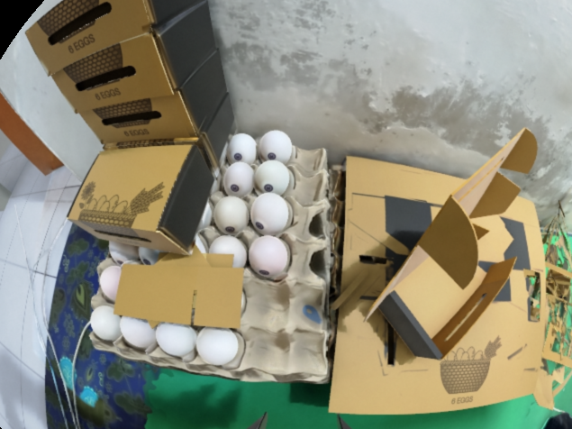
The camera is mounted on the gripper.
In the wrist-mounted camera's picture, how far above or below the tool's aim does the egg seen at [213, 341] appear?
Up by 0.8 cm.
Are my finger tips less than 57 cm off from the brown cardboard box seen at [435, 305]?
[A] Yes
[B] No
[A] Yes
In the approach direction, what's the distance between the fingertips and the point at [139, 291]?
[A] 30.2 cm
[B] 17.1 cm
[C] 9.7 cm
[C] 9.7 cm
How far away is the point at [355, 384] from the hand's fingertips?
[A] 29.4 cm
[B] 17.6 cm
[C] 10.5 cm
[D] 49.0 cm
[B] 17.6 cm
